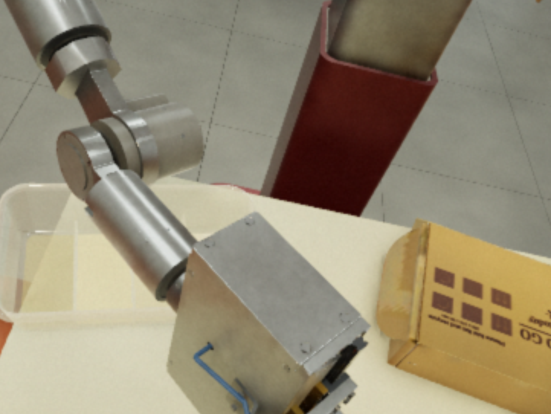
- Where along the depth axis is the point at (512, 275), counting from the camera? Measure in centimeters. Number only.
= 54.0
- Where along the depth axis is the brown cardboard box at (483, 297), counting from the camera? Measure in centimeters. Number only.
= 51.2
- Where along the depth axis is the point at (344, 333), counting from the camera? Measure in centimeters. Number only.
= 24.1
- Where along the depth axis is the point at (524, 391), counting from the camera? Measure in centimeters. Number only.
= 46.9
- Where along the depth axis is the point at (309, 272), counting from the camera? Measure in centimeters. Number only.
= 25.9
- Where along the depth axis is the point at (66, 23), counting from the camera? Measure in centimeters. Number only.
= 36.7
